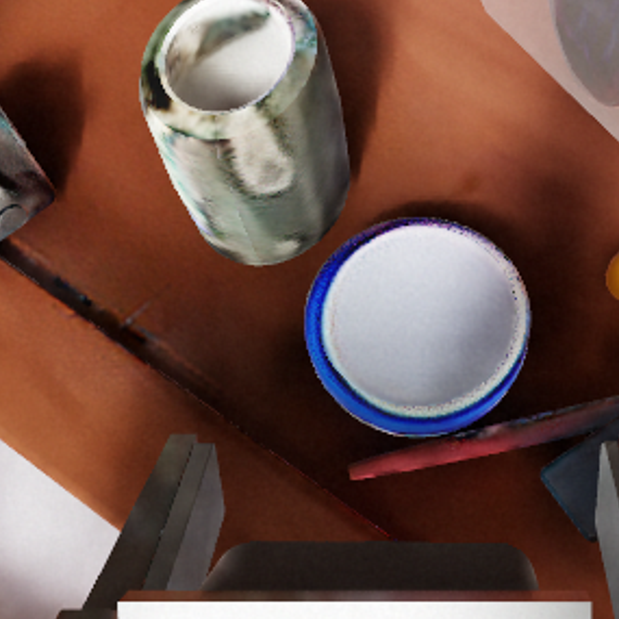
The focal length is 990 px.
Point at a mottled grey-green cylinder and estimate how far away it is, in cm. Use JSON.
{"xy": [231, 105], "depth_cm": 20.8}
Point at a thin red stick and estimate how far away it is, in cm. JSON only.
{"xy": [554, 424], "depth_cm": 20.3}
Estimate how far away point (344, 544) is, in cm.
7.3
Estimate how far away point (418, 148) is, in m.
0.229
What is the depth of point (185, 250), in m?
0.221
